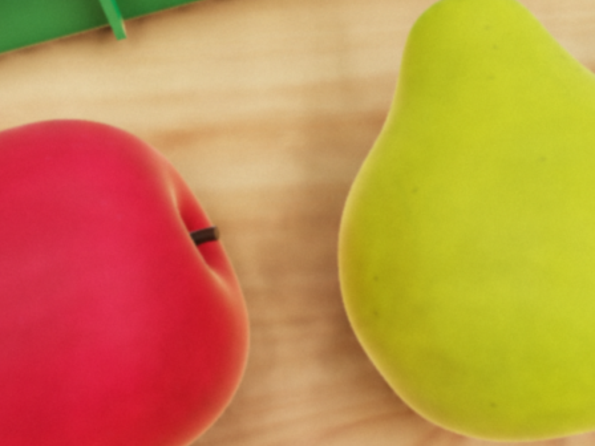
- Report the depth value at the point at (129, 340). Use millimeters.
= 127
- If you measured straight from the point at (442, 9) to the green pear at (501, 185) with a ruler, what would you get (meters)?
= 0.044
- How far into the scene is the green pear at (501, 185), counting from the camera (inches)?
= 4.9
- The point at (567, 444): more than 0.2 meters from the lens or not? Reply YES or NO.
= NO
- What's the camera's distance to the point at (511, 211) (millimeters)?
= 122
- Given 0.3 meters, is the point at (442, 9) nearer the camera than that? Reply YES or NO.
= YES
